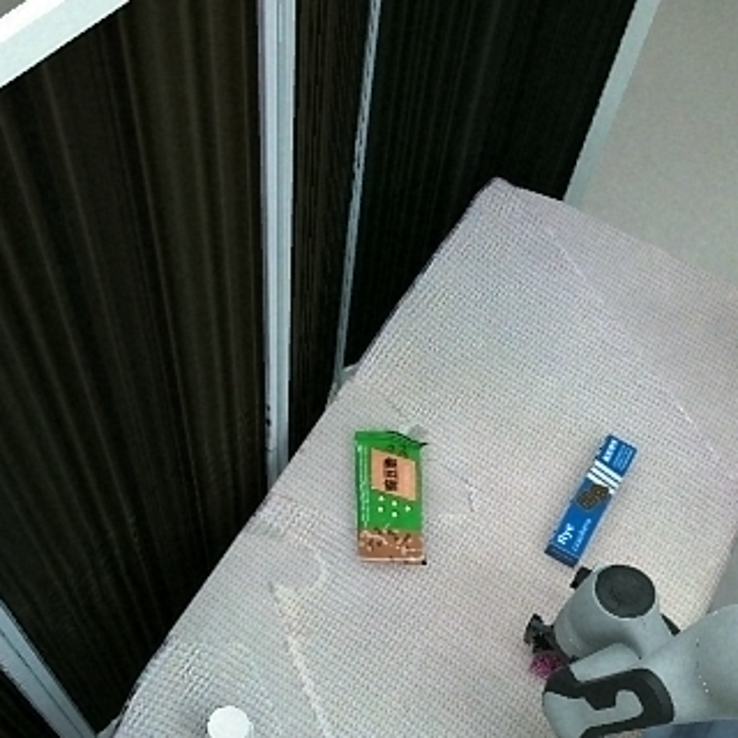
The breadth of the green snack bag located at 397,501 is about 10 cm.
The longest visible dimension of the green snack bag located at 397,501 is 21 cm.
